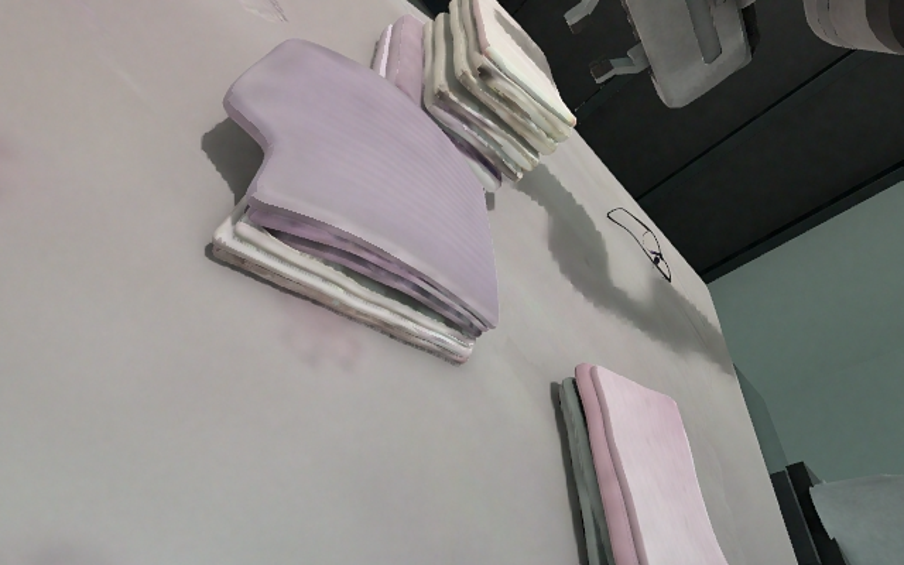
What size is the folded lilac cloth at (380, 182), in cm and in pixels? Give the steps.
Physical span ≈ 16.6 cm
Opposite edges: (223, 104), (491, 238)
Span in pixels = √((491 - 223)² + (238 - 104)²) = 300 px
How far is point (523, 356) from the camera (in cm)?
35.3
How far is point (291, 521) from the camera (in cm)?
17.6
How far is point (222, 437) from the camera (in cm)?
17.5
